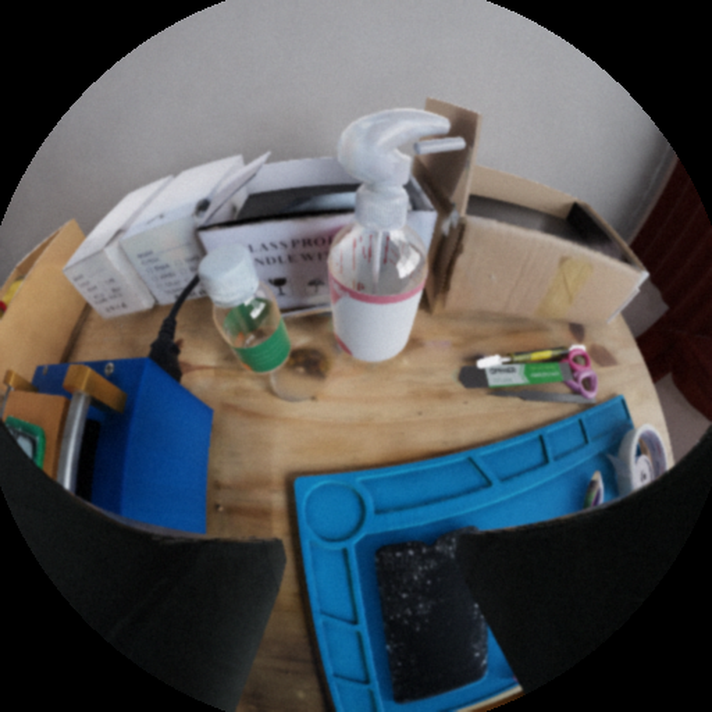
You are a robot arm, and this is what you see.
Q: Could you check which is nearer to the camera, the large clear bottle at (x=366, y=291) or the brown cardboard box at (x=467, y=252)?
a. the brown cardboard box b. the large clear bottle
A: b
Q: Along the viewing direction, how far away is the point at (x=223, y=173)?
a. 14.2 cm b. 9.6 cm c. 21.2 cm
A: c
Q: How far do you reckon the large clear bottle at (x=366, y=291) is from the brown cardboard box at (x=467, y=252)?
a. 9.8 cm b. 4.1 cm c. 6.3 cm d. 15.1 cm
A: a
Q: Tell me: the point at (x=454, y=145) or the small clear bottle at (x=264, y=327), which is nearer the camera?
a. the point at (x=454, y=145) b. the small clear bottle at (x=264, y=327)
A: a
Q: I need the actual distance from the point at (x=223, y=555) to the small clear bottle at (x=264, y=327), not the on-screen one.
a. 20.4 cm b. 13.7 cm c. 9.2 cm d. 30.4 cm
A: b
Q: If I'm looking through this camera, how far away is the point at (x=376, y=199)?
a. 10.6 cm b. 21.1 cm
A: a
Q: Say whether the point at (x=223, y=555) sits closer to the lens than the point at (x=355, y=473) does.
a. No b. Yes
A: b
